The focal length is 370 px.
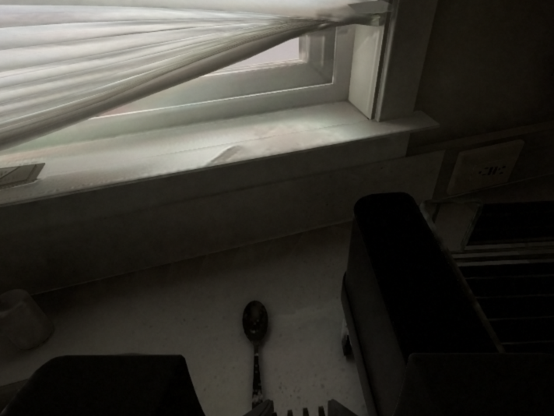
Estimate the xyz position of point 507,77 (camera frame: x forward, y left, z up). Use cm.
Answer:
(55.8, -34.4, 19.4)

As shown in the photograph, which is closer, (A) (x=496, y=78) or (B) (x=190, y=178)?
(B) (x=190, y=178)

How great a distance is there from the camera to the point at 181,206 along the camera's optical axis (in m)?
0.502

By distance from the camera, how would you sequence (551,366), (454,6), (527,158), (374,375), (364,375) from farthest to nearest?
(527,158)
(454,6)
(364,375)
(374,375)
(551,366)

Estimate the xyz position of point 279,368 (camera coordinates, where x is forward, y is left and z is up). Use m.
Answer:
(0.429, -0.003, -0.182)

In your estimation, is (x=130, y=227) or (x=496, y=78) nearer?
(x=130, y=227)

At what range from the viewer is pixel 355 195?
585 mm

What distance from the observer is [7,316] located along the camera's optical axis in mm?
412

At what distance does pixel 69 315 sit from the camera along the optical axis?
1.603ft

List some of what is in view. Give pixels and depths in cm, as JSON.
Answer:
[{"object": "spoon", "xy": [252, 329], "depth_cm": 46.4}]

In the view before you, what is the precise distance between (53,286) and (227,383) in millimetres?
287

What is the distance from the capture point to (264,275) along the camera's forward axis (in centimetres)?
53.2

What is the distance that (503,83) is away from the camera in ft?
1.848

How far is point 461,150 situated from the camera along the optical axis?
59.4 cm

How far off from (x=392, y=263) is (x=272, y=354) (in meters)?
0.175

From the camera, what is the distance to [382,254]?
40.9 centimetres

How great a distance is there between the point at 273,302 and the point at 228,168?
18.6cm

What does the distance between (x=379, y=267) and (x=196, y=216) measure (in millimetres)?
252
